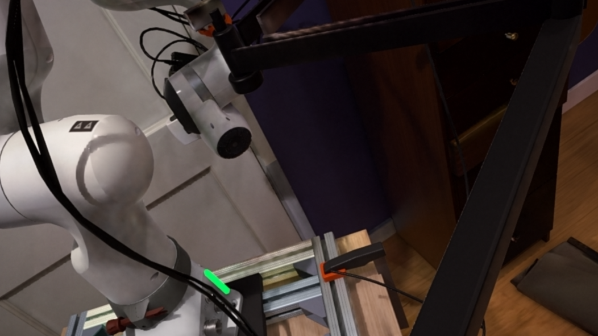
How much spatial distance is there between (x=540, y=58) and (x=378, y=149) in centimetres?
111.1

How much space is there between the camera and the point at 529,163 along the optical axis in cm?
24.3

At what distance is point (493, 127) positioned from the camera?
101.8 cm

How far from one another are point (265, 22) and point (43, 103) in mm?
763

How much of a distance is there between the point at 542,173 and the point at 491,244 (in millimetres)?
1199

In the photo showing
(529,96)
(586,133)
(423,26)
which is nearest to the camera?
(529,96)

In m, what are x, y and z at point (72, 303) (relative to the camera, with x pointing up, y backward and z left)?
(-0.397, -1.258, 0.662)

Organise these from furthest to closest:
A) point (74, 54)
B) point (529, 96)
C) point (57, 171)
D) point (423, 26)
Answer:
point (74, 54), point (57, 171), point (423, 26), point (529, 96)

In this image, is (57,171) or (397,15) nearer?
(397,15)

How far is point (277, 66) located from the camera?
1.341 ft

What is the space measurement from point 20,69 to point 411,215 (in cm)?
131.5

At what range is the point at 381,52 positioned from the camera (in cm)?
101.9

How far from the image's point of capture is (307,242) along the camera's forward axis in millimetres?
733

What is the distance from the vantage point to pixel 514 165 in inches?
9.42

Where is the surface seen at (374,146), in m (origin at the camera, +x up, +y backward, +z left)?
(0.068, -1.417, -0.244)

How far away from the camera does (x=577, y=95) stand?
1.902 metres

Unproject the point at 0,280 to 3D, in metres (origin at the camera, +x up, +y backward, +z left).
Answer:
(-0.288, -1.103, 0.766)

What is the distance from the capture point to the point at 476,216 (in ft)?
0.739

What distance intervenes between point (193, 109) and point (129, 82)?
381mm

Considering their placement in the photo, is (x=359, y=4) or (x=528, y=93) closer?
(x=528, y=93)

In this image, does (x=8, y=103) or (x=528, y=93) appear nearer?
(x=528, y=93)

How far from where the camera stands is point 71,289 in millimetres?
1234

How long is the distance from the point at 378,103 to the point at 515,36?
1.270 feet
